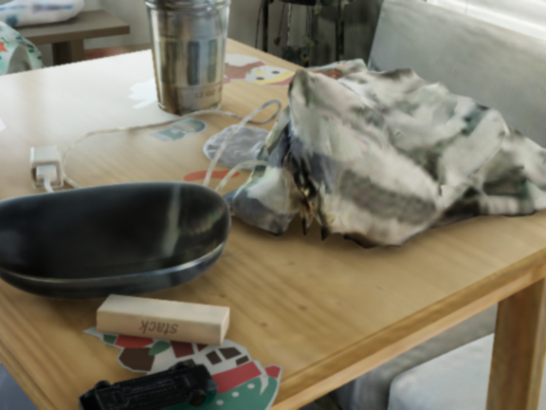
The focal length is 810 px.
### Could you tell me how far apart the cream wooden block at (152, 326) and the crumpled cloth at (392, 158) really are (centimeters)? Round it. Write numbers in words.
twenty-two centimetres

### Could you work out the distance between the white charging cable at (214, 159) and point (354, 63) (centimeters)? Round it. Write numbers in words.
one hundred forty-three centimetres

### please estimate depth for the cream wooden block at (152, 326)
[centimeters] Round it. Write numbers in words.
forty-eight centimetres

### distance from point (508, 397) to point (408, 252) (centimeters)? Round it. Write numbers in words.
twenty-eight centimetres

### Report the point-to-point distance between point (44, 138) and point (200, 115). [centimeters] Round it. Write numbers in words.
sixteen centimetres

